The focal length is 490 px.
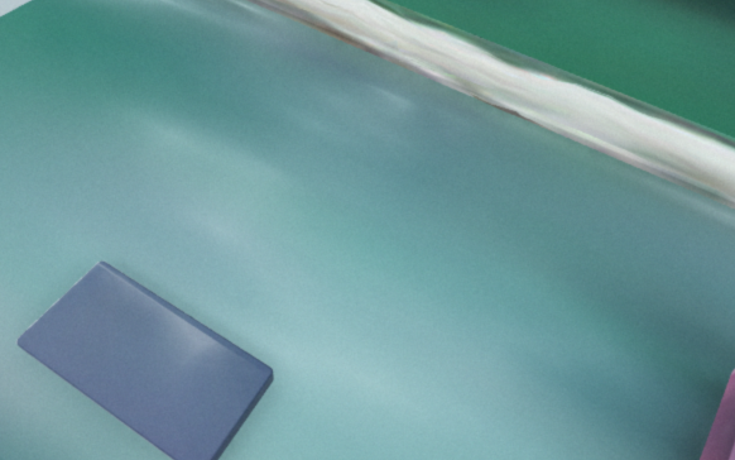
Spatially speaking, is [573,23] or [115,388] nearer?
[115,388]

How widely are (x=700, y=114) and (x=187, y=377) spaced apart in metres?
0.323

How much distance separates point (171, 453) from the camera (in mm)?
144

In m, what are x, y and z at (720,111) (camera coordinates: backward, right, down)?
(-0.319, 0.210, -0.070)

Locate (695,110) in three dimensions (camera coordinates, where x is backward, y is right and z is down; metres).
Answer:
(-0.316, 0.194, -0.071)

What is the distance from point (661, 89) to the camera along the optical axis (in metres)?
0.325

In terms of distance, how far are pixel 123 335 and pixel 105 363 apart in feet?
0.035

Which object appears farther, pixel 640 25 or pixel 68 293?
pixel 640 25

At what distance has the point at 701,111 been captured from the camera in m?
0.316

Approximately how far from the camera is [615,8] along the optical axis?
1.230 ft

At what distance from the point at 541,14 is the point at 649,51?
0.074 metres

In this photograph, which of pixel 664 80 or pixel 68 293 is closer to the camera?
pixel 68 293

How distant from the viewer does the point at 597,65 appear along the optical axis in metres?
0.332

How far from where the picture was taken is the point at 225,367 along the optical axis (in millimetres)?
162

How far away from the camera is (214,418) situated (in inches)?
5.97

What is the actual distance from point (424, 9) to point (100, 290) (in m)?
0.279

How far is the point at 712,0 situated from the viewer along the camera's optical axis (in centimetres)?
39.6

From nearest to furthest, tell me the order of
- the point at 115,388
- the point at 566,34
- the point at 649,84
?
the point at 115,388 → the point at 649,84 → the point at 566,34

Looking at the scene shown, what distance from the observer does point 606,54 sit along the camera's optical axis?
13.38 inches

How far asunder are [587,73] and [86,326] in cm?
31.3

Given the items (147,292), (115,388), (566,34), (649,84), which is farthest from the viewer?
(566,34)

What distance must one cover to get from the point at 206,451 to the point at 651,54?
0.357 m

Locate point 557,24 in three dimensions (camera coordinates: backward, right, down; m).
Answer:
(-0.354, 0.127, -0.139)
